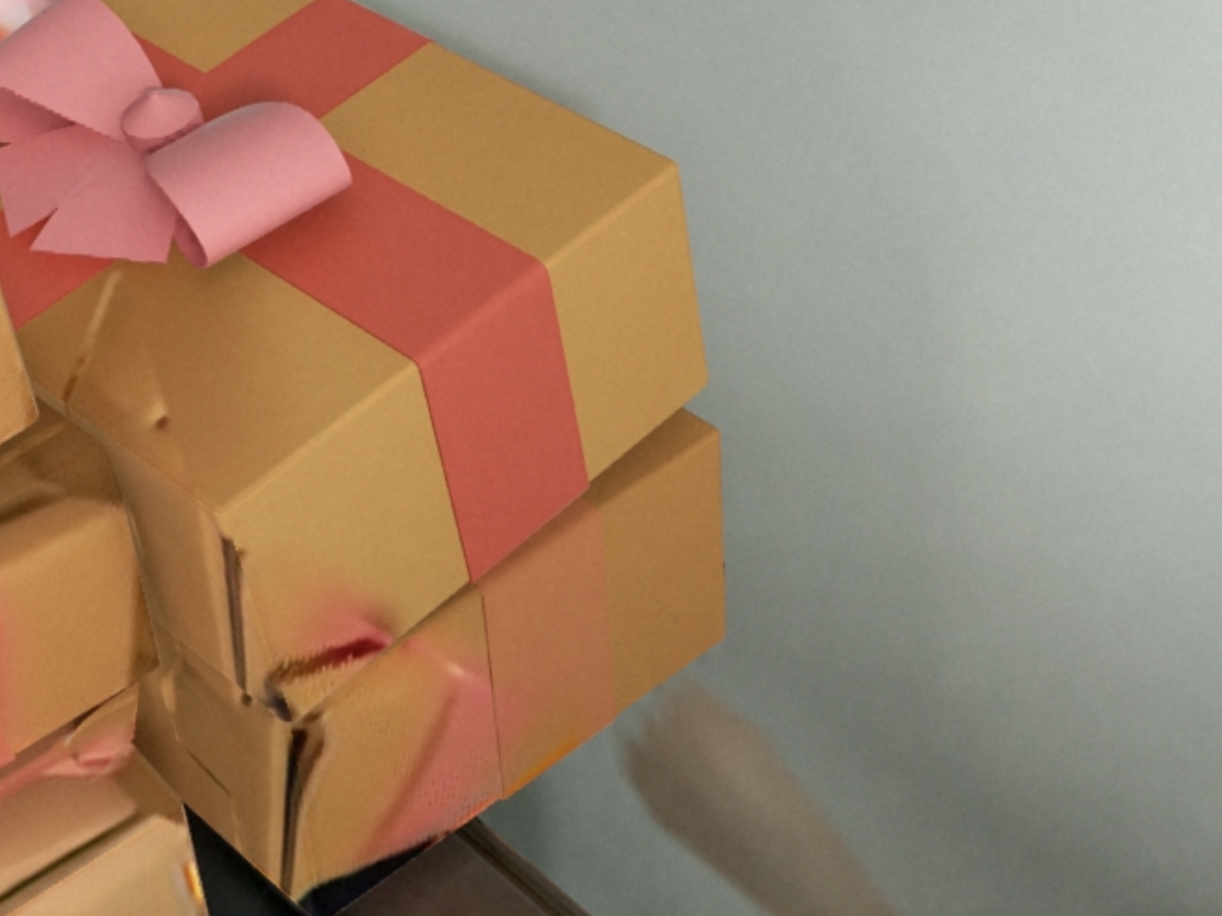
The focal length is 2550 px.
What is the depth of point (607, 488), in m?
0.387
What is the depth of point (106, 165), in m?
0.375
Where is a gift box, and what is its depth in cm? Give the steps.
Position in the image: (262, 147)
Opposite edges: (53, 407), (548, 98)
Apparent size = sqrt((548 - 53)^2 + (407 - 98)^2) = 584 px
True size ≈ 8.7 cm
Depth = focal length * true size / apparent size = 2550 * 8.7 / 584 = 38.0 cm
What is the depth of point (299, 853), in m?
0.374
